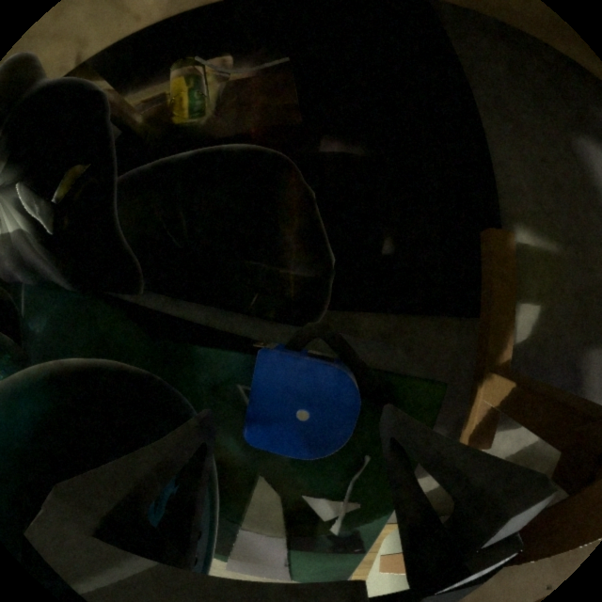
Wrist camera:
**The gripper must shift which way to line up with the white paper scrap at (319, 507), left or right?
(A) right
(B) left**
(A) right

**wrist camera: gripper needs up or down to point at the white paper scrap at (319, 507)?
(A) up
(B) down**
(B) down

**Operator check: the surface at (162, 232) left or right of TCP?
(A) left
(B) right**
(A) left

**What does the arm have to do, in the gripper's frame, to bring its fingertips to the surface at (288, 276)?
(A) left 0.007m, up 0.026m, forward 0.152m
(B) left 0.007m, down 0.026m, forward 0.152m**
(A) left 0.007m, up 0.026m, forward 0.152m

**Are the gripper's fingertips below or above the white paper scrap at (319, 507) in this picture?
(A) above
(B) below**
(A) above

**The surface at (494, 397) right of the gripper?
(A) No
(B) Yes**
(B) Yes

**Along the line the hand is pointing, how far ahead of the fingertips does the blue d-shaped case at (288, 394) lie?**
0.022m

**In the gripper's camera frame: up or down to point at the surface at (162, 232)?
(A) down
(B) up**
(B) up

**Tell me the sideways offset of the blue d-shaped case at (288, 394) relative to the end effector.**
left 0.005m

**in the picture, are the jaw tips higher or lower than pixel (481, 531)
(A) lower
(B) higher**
(B) higher

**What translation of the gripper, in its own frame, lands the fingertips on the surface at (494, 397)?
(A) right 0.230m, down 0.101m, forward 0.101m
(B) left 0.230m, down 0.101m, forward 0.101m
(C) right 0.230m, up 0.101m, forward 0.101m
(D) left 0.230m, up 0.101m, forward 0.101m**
(A) right 0.230m, down 0.101m, forward 0.101m

